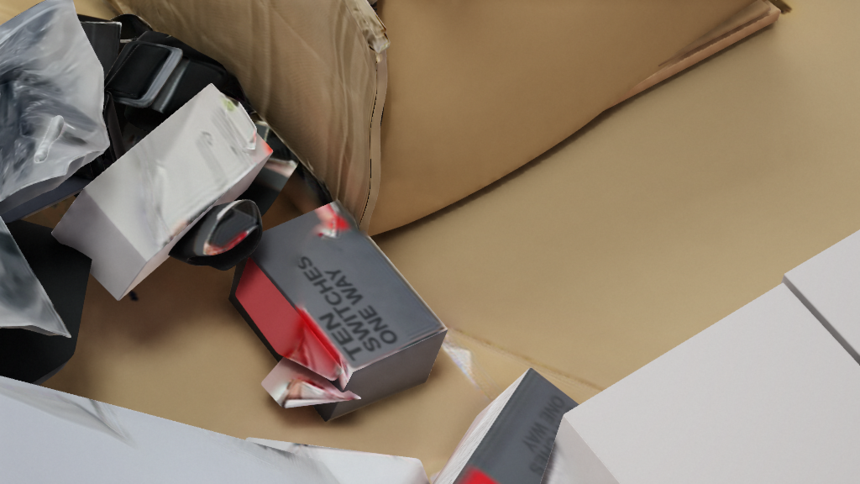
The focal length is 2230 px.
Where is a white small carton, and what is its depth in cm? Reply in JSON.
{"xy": [138, 204], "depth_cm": 95.9}
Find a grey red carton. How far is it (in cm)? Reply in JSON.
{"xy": [328, 304], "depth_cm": 100.3}
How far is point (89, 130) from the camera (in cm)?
93.0
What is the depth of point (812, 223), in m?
1.15
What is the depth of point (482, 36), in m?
1.03
